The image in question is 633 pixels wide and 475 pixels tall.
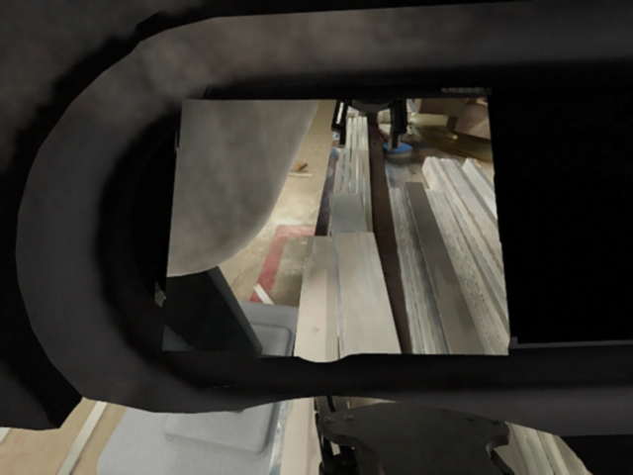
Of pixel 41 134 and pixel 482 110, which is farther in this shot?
pixel 482 110

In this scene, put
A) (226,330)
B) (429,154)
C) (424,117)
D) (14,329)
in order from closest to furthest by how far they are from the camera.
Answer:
1. (14,329)
2. (226,330)
3. (429,154)
4. (424,117)

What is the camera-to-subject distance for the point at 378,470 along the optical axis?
0.09 metres

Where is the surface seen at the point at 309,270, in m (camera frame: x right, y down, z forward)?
(-0.009, 0.038, 0.263)

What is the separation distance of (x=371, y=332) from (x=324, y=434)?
11.1cm

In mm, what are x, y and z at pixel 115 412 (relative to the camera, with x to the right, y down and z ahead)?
(-754, 654, 859)

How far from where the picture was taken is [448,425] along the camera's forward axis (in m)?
0.11

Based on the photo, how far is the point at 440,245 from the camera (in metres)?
0.29

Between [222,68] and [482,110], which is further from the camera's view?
[482,110]

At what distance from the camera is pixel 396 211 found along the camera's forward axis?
35.4 centimetres

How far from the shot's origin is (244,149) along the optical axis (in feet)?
0.20

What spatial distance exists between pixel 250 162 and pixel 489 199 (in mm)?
454

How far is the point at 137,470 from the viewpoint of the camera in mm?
535

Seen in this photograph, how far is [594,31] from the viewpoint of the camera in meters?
0.02

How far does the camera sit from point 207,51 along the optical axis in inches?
0.67

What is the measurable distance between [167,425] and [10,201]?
794 millimetres

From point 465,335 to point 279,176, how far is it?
0.746 feet
